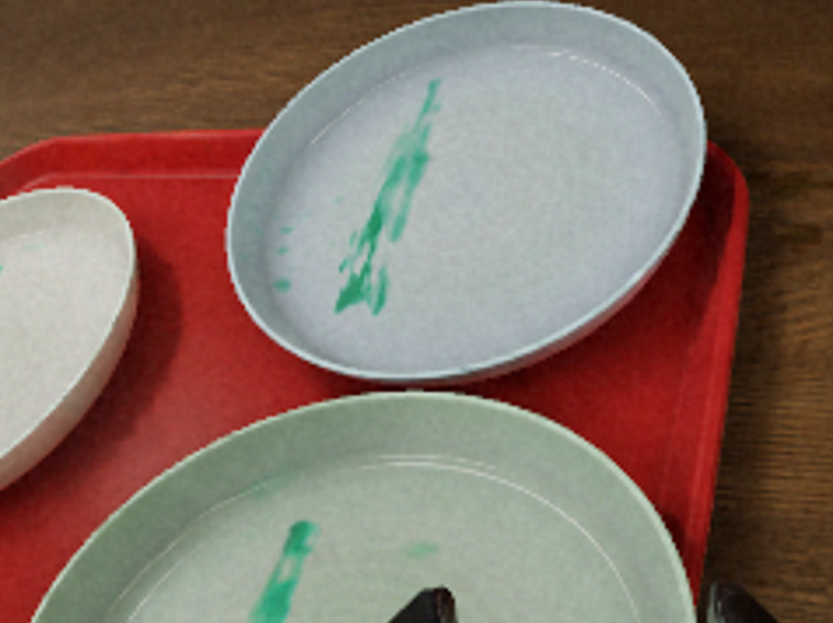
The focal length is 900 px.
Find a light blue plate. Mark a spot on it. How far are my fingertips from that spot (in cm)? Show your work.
Where the fingertips would meet: pixel (581, 621), depth ≈ 9.1 cm
Light blue plate: pixel (554, 187), depth ≈ 33.2 cm
Ahead = object depth − fingertip depth = 33.2 − 9.1 = 24.1 cm
Right of the fingertips ≈ -0.3 cm
Down from the fingertips ≈ -4.7 cm
Distance = √(ahead² + right² + down²) = √(24.1² + (-0.3)² + (-4.7)²) = 24.6 cm
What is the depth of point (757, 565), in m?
0.22
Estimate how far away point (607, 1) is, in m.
0.47
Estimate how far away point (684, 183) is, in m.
0.32
